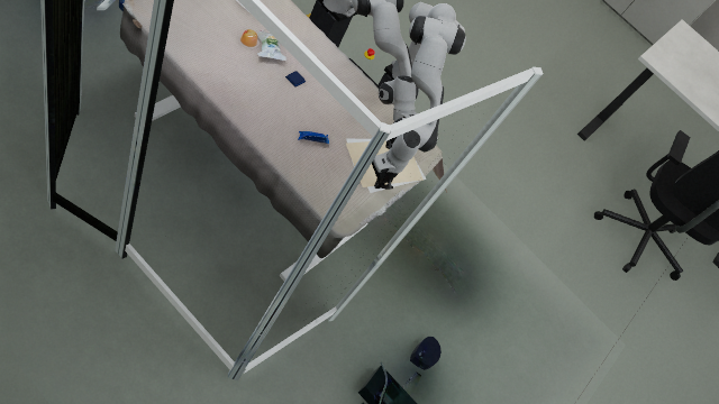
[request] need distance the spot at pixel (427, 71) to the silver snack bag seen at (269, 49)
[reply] ~0.79m
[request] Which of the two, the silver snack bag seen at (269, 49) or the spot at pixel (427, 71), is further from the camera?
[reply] The silver snack bag seen at (269, 49)
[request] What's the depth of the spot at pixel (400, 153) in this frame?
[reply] ~2.44m
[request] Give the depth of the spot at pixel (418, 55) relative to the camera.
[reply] ~2.46m
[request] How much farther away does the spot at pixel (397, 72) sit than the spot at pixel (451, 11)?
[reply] ~0.50m
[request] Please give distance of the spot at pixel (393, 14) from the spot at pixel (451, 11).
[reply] ~0.26m
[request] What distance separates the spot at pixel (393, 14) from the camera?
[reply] ~2.70m
